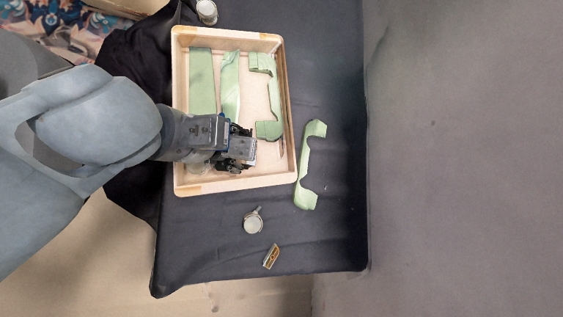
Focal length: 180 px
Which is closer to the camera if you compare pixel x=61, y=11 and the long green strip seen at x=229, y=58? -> the long green strip seen at x=229, y=58
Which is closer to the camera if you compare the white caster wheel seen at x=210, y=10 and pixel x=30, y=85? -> pixel x=30, y=85
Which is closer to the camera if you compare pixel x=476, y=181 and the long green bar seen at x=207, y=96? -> pixel x=476, y=181
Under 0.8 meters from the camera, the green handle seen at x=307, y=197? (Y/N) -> Y
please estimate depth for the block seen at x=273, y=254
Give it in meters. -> 0.461 meters
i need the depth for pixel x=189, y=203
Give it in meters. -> 0.456 meters
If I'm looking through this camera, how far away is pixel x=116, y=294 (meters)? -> 0.736 meters
